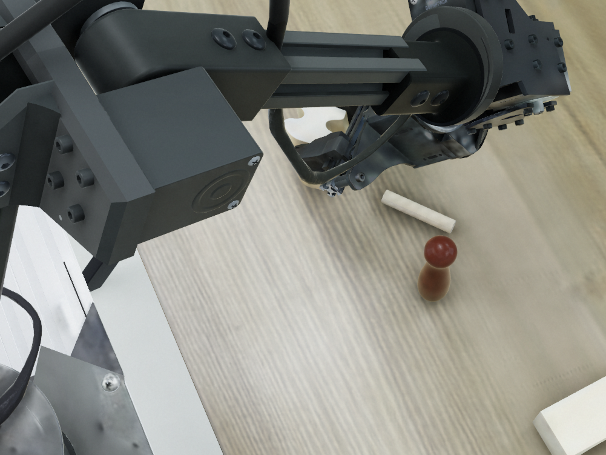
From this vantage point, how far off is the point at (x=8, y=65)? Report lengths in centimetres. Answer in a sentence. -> The point at (x=8, y=65) has a depth from the camera of 29.5 cm.
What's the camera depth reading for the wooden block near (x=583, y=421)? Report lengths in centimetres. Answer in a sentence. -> In camera coordinates, the wooden block near (x=583, y=421) has a depth of 58.6 cm.
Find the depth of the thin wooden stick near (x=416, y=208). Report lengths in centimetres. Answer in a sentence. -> Relative to the camera, the thin wooden stick near (x=416, y=208) sits at a depth of 65.9 cm.
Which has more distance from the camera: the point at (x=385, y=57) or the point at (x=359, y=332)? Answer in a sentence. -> Of the pair the point at (x=359, y=332) and the point at (x=385, y=57), the one farther out is the point at (x=359, y=332).
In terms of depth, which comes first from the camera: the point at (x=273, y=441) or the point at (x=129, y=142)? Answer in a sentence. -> The point at (x=273, y=441) and the point at (x=129, y=142) differ in depth, and the closer of them is the point at (x=129, y=142).
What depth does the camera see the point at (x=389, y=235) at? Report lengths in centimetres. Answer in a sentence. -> The distance from the camera to the point at (x=389, y=235) is 66.3 cm.
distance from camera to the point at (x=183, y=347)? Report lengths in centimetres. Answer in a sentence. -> From the viewpoint of this photo, the point at (x=183, y=347) is 64.1 cm away.
